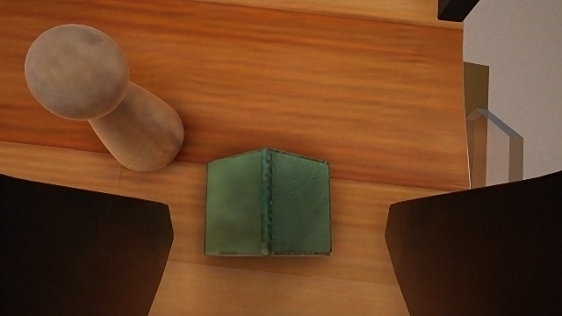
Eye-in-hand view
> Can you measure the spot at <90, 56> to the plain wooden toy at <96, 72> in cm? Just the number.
0.3
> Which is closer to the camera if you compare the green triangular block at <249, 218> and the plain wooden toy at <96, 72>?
plain wooden toy
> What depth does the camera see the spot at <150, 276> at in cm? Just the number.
9.7
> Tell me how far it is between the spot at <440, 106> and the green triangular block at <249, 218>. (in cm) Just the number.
7.6
